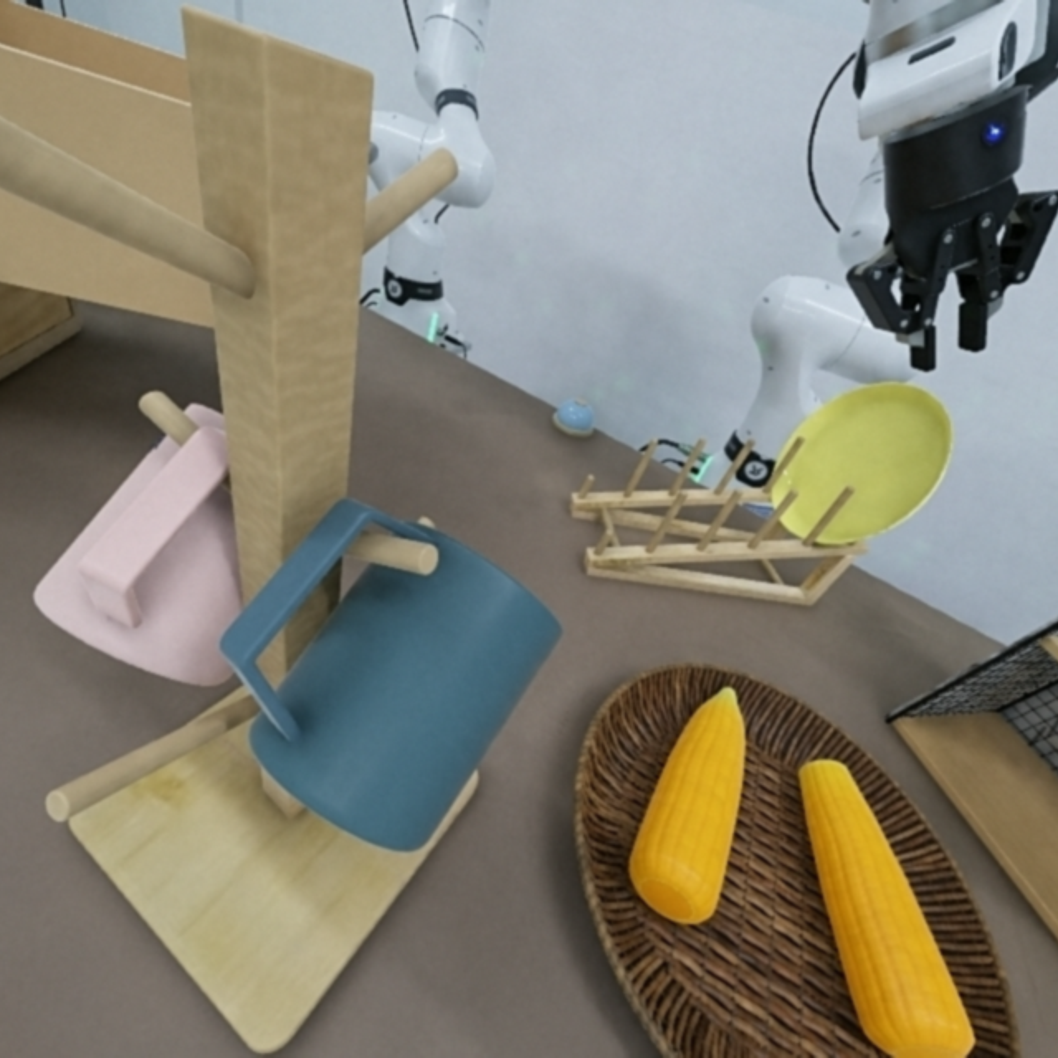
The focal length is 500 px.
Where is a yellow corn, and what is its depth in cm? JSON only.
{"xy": [688, 784], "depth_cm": 31.6}
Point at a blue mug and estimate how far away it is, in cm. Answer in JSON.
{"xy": [402, 759], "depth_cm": 15.5}
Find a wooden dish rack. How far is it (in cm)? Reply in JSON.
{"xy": [804, 594], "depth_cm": 59.5}
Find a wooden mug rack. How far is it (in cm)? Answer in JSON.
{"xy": [278, 308], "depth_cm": 11.2}
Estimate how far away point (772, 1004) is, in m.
0.28
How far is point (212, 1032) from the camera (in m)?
0.22
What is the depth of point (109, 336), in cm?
62.0
